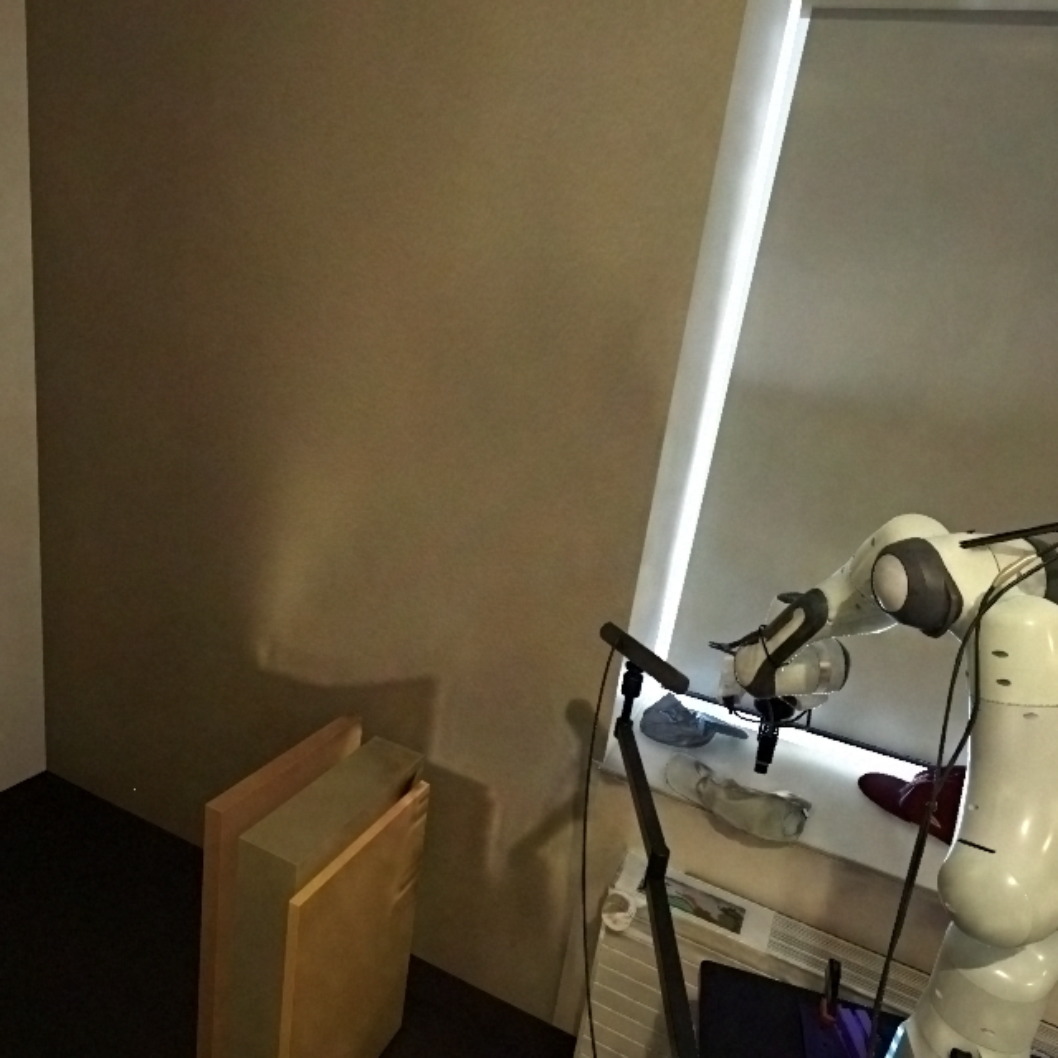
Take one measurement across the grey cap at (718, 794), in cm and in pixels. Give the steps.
Physical span ~ 27.1 cm
Edge pixels: (666, 775), (804, 825)
Span in the image = sqrt((804 - 666)**2 + (825 - 775)**2) = 147 px
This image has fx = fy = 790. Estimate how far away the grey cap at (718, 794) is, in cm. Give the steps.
Distance from the camera = focal length * physical span / span in the image = 790 * 27.1 / 147 = 145.6 cm
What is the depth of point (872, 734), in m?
1.768
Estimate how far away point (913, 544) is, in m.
0.917
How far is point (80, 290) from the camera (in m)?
1.968
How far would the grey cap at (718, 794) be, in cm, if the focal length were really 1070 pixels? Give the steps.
Distance from the camera = focal length * physical span / span in the image = 1070 * 27.1 / 147 = 197.3 cm
